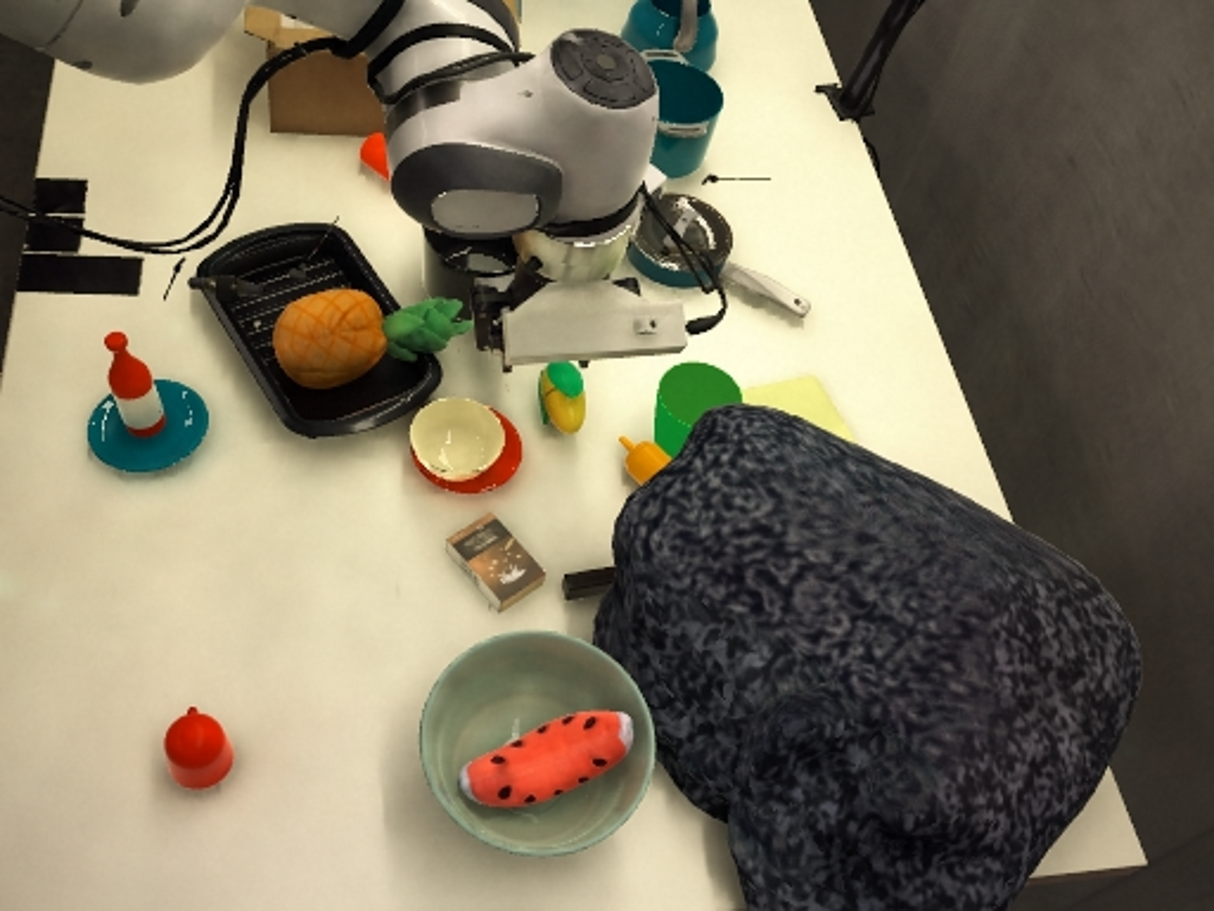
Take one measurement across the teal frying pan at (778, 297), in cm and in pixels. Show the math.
True span ≈ 10.4 cm
Edge pixels: (721, 265), (810, 310)
Apparent span = √((810 − 721)² + (310 − 265)²) = 100 px
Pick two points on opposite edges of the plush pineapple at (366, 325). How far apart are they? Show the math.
True span ≈ 15.8 cm
Edge pixels: (277, 356), (444, 299)
Apparent span = √((444 − 277)² + (356 − 299)²) = 176 px
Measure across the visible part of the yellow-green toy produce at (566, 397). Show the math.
True span ≈ 4.4 cm
Edge pixels: (538, 397), (585, 397)
Apparent span = 585 − 538 = 47 px
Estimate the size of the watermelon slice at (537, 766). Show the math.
True span ≈ 12.6 cm
Edge pixels: (473, 799), (630, 720)
Apparent span = √((630 − 473)² + (799 − 720)²) = 176 px
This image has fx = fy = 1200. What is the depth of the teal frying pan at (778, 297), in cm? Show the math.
Depth = focal length × true span / apparent span = 1200 × 10.4 / 100 = 124.8 cm
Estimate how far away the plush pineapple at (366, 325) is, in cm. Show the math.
Depth = focal length × true span / apparent span = 1200 × 15.8 / 176 = 107.7 cm
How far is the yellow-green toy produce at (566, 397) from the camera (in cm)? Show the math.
Depth = focal length × true span / apparent span = 1200 × 4.4 / 47 = 112.3 cm
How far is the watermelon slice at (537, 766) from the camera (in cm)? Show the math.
Depth = focal length × true span / apparent span = 1200 × 12.6 / 176 = 85.9 cm
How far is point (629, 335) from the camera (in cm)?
87.4
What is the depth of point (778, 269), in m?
1.29
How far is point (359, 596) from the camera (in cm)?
98.1
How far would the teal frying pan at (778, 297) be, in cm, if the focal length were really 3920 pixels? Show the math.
Depth = focal length × true span / apparent span = 3920 × 10.4 / 100 = 407.7 cm
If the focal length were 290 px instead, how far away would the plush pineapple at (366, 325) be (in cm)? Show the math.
Depth = focal length × true span / apparent span = 290 × 15.8 / 176 = 26.0 cm
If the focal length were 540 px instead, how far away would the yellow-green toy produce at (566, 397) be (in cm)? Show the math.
Depth = focal length × true span / apparent span = 540 × 4.4 / 47 = 50.6 cm
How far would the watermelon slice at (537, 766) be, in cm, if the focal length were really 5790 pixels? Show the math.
Depth = focal length × true span / apparent span = 5790 × 12.6 / 176 = 414.5 cm
